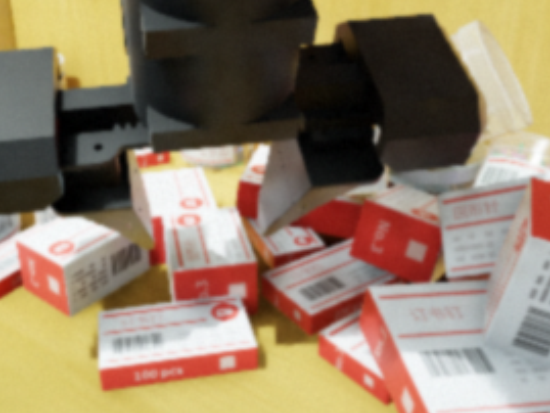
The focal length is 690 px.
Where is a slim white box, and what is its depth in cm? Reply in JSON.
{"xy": [211, 342], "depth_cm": 28.0}
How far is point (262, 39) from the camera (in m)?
0.192
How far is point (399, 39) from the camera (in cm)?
25.0
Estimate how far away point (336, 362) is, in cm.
27.8
